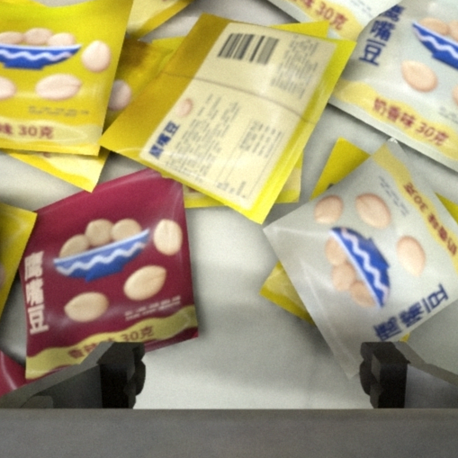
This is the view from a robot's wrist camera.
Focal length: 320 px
left shift needed to align gripper with the white packet at 372,231?
no
The yellow packet at 236,123: how far in front of the fingers, along the direction the hand points, in millimeters?
78 millimetres
Gripper-to-yellow packet at 236,123 alignment offset, please. (in millimeters)
8 millimetres to the left and 97 millimetres up
left or right of the jaws: the spot at 270,176
right
how far is the spot at 39,290 off the gripper centerline, left or right, in millimeters?
130 millimetres to the left
What is the forward (approach-axis) distance from the jaw tips to the white packet at 372,231, in millimeters?
66 millimetres
Robot self-check: advance 160 millimetres in gripper direction; still short of the spot at 39,290?
no
